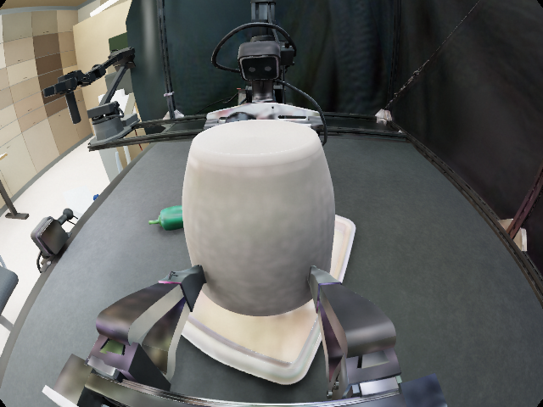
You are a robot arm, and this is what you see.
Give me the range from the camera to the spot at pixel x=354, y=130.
57.0 cm
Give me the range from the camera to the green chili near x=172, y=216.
28.4 cm
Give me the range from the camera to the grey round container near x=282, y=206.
11.7 cm
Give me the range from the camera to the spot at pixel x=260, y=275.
13.0 cm
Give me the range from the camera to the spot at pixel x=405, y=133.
57.8 cm
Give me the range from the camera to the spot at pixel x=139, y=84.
71.7 cm
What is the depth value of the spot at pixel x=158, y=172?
43.4 cm
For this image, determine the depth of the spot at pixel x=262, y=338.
18.2 cm
